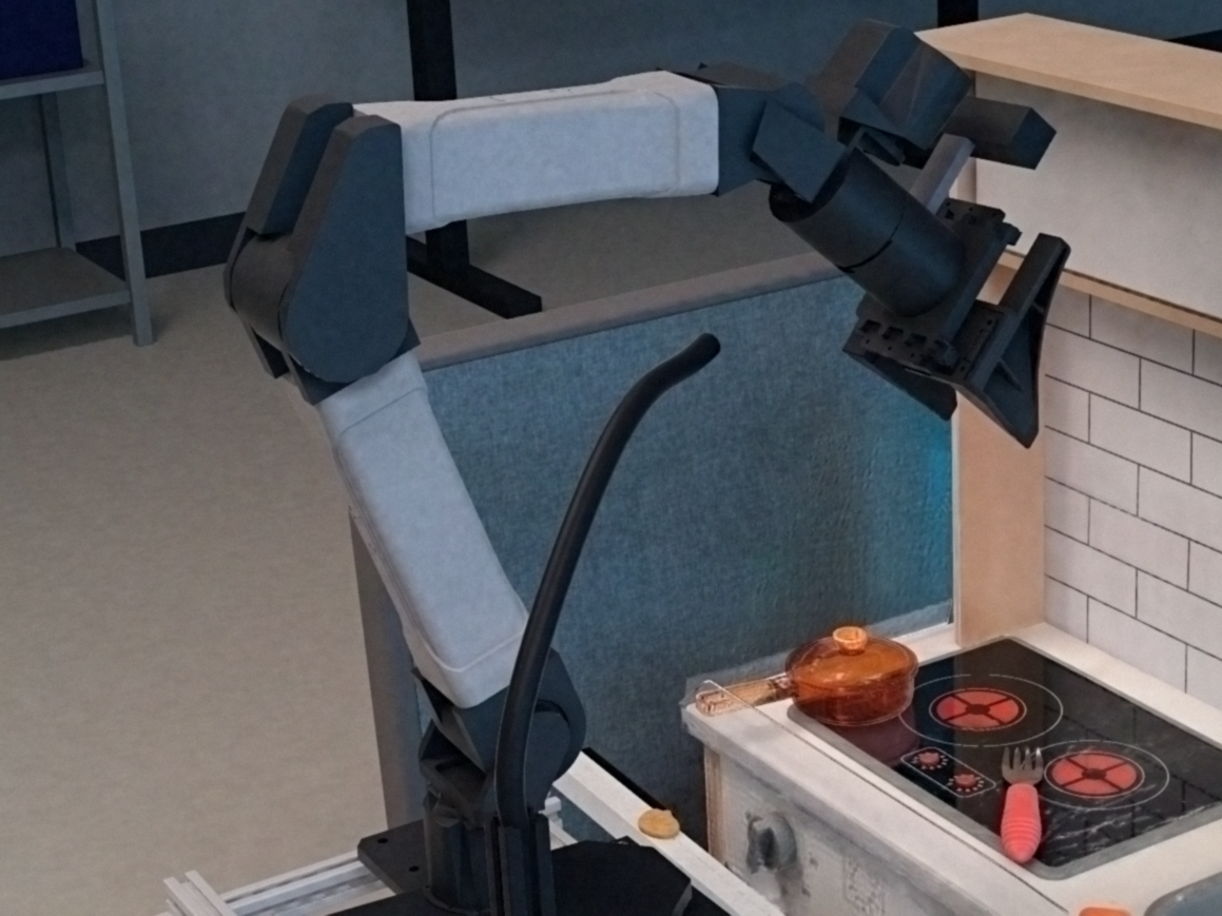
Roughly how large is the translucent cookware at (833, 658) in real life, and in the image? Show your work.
Actual size ≈ 8.2 cm
Opposite edges: (789, 658), (914, 658)
Size in pixels = 914 - 789 = 125 px
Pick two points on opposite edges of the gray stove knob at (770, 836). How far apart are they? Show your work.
Actual size ≈ 4.1 cm
Opposite edges: (770, 810), (770, 873)
Size in pixels = 873 - 810 = 63 px
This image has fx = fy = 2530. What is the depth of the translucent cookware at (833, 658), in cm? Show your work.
Depth = focal length · actual size / size in pixels = 2530 · 8.2 / 125 = 166.0 cm
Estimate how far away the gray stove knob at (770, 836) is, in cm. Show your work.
Depth = focal length · actual size / size in pixels = 2530 · 4.1 / 63 = 164.7 cm
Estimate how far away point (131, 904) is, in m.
2.831
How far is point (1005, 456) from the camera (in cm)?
174.0
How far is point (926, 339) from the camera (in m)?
1.393
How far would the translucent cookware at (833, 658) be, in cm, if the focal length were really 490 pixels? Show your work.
Depth = focal length · actual size / size in pixels = 490 · 8.2 / 125 = 32.1 cm
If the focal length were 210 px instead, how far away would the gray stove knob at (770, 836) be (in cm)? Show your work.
Depth = focal length · actual size / size in pixels = 210 · 4.1 / 63 = 13.7 cm
